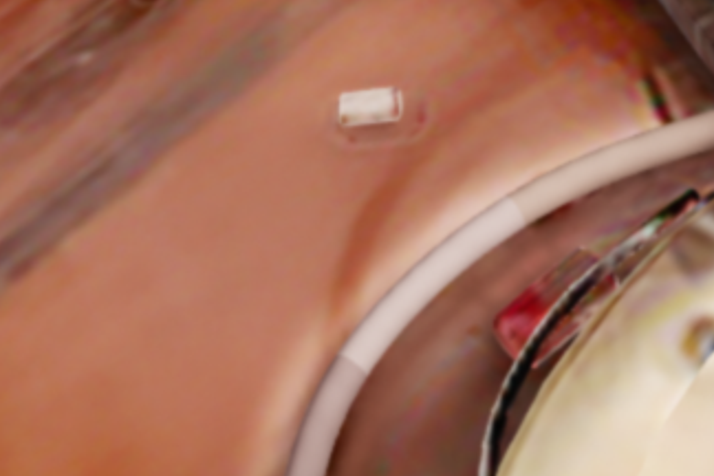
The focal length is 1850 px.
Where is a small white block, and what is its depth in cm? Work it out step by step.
Position in the image: (380, 111)
Edges: (337, 110), (400, 103)
Span in the image = √((400 − 337)² + (110 − 103)²) = 63 px
Physical span ≈ 1.1 cm
Distance = focal length × physical span ÷ span in the image = 1850 × 1.1 ÷ 63 = 32.3 cm
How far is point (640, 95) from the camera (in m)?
0.299
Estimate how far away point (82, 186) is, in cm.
31.6
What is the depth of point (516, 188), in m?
0.294
